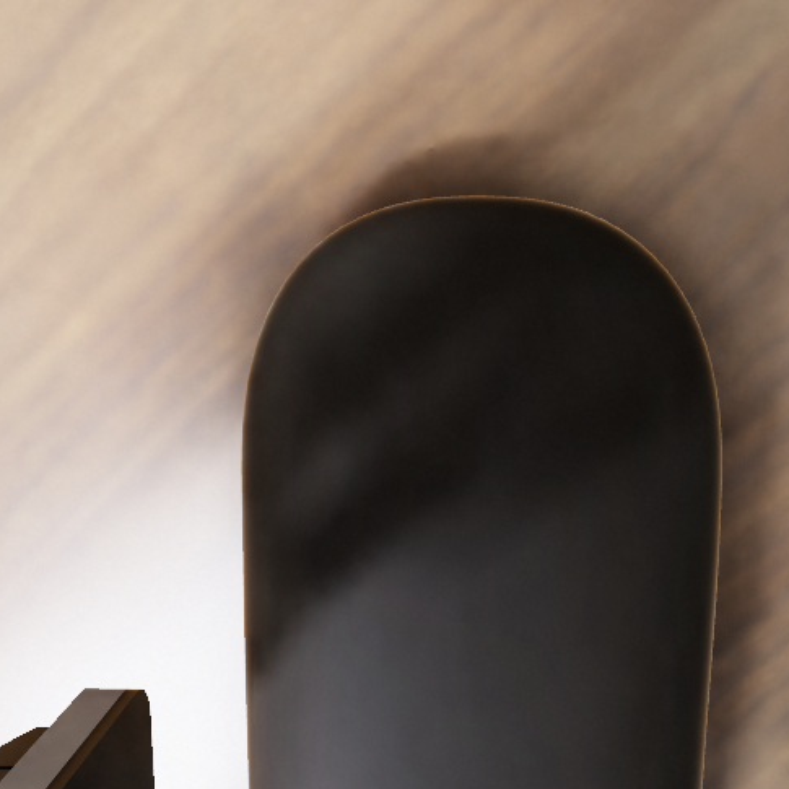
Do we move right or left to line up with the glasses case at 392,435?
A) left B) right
A) left
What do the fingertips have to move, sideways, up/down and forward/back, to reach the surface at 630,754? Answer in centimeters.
right by 2.0 centimeters, down by 0.7 centimeters, forward by 1.1 centimeters
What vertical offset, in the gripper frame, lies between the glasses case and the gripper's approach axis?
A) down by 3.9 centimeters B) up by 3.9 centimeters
B) up by 3.9 centimeters
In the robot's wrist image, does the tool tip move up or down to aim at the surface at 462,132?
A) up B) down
A) up
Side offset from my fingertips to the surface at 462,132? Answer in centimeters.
left by 0.4 centimeters
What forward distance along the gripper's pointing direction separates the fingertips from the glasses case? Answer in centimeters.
1.3 centimeters
